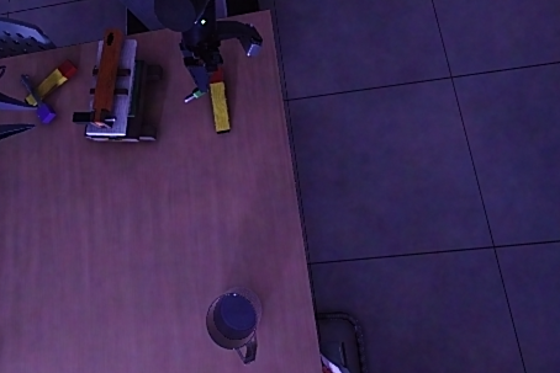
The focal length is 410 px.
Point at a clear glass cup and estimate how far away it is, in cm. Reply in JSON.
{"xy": [241, 312], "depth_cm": 64.9}
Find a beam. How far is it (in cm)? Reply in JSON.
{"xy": [102, 97], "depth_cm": 72.1}
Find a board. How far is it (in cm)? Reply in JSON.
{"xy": [126, 60], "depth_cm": 76.8}
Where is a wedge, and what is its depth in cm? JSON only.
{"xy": [217, 96], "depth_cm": 79.2}
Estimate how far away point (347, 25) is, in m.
1.60
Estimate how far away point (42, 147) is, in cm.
83.6
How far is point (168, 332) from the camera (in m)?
0.71
